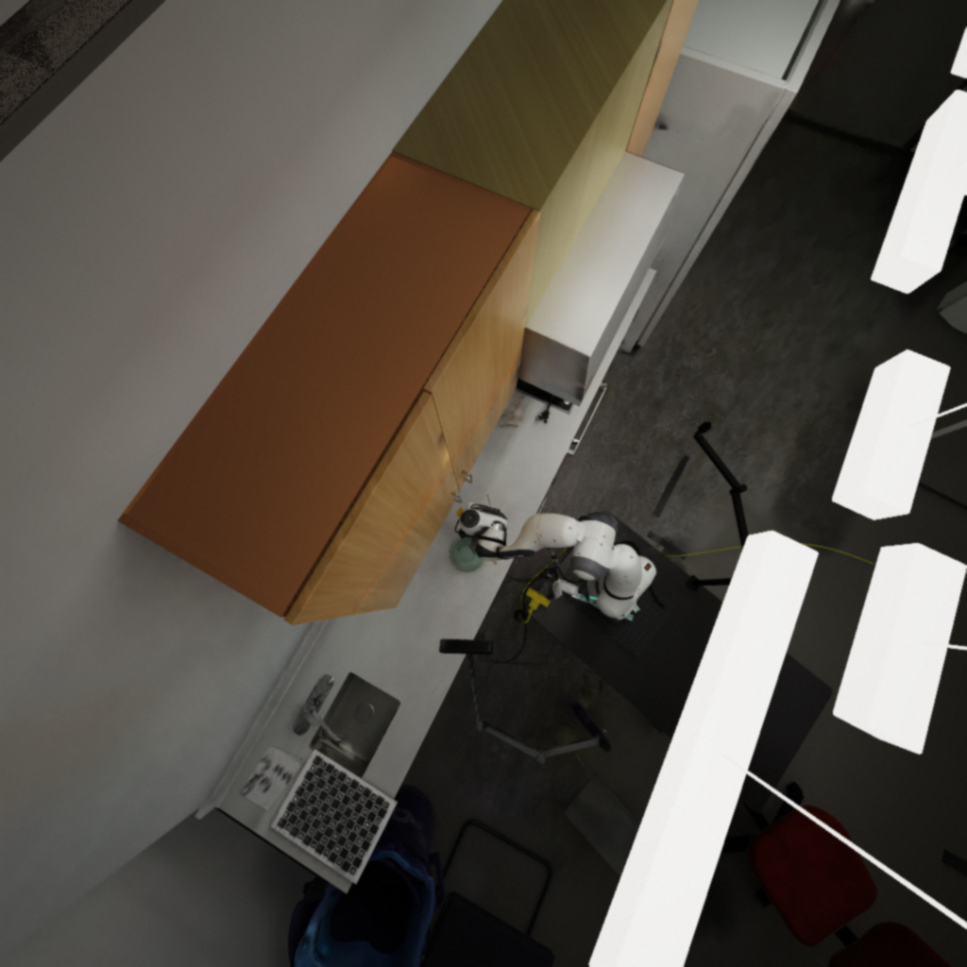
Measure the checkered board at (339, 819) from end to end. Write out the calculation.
Actual span: about 39.7 cm
Endpoints: (291, 788), (376, 842)
Span in the image = sqrt((376 - 291)^2 + (842 - 788)^2) = 101 px
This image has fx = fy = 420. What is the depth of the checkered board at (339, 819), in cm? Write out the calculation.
Distance = focal length * actual span / span in the image = 420 * 39.7 / 101 = 165.1 cm
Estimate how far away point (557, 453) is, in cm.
203.8
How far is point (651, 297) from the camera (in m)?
2.609
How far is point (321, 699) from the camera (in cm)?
177.0
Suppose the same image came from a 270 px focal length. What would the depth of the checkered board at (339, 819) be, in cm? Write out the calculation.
Distance = focal length * actual span / span in the image = 270 * 39.7 / 101 = 106.1 cm
